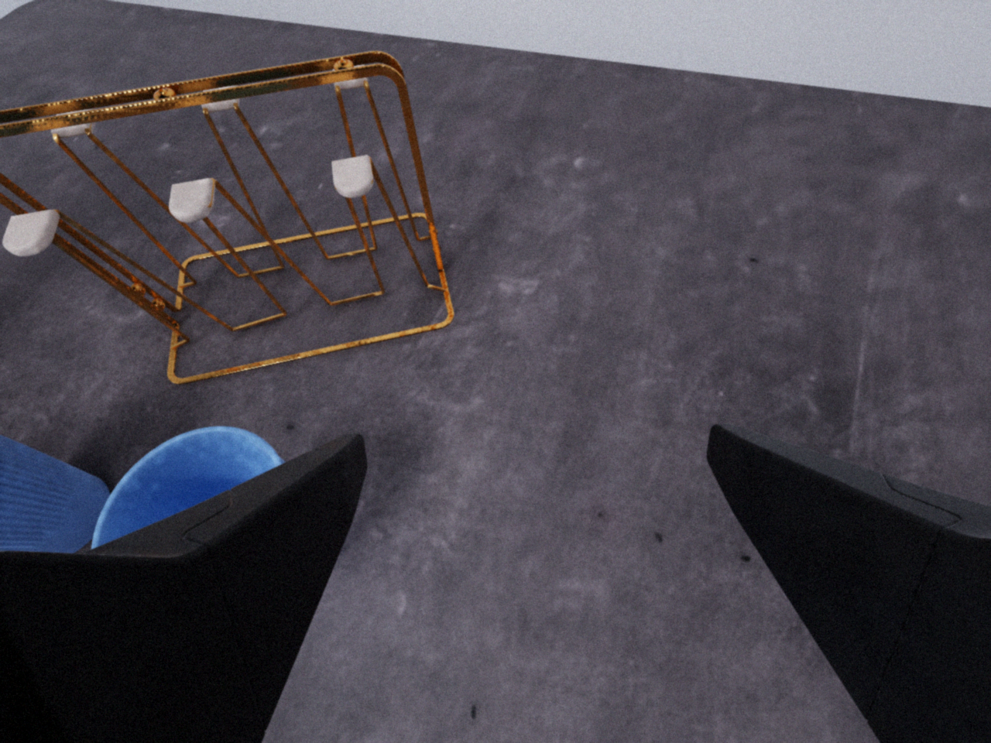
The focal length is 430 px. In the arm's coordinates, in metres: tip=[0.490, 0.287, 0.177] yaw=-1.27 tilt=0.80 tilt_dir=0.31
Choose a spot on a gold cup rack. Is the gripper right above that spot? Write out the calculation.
Gold cup rack: pixel (23, 237)
Going straight down, the gripper lands at: (518, 531)
Gap right in the picture ≈ -0.248 m
Gap up in the picture ≈ 0.130 m
Picture right, in the arm's axes = (cos(yaw), sin(yaw)) = (cos(-1.27), sin(-1.27)) = (0.296, -0.955)
Picture up, in the arm's axes = (-sin(yaw), cos(yaw)) = (0.955, 0.296)
Move = gap right × picture right + gap up × picture up = -0.248 × (0.296, -0.955) + 0.130 × (0.955, 0.296) = (0.051, 0.275) m
Goal = tip + move = (0.490, 0.287) + (0.051, 0.275) = (0.541, 0.562) m
Distance to move = √(0.051² + 0.275²) = 0.280 m
Lined up (within 0.02 m)? 0.280 ≥ 0.02, so no
